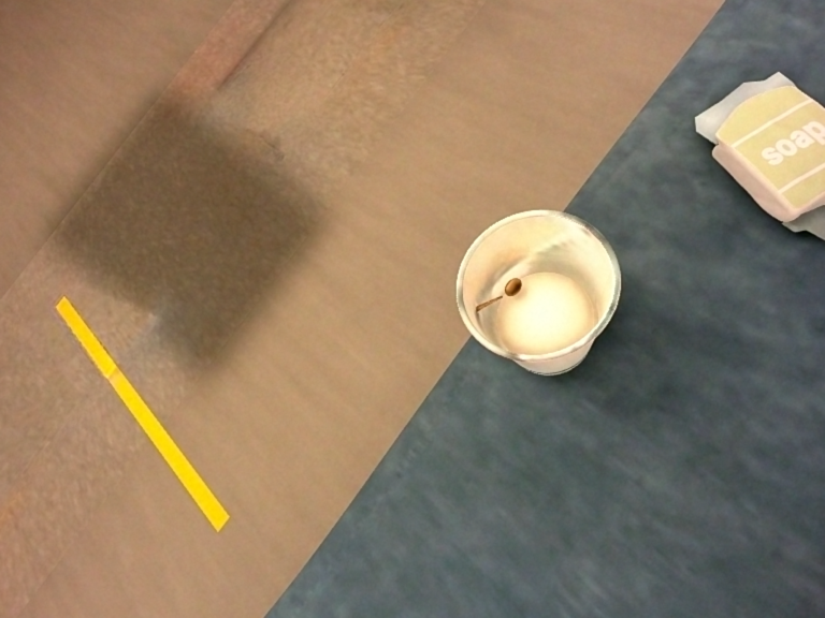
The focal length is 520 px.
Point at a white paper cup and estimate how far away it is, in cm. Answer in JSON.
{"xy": [558, 306], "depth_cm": 27.2}
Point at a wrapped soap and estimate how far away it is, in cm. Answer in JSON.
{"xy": [777, 164], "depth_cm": 27.6}
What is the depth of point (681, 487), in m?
0.269
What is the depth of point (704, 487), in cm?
26.6
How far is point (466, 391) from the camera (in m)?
0.325
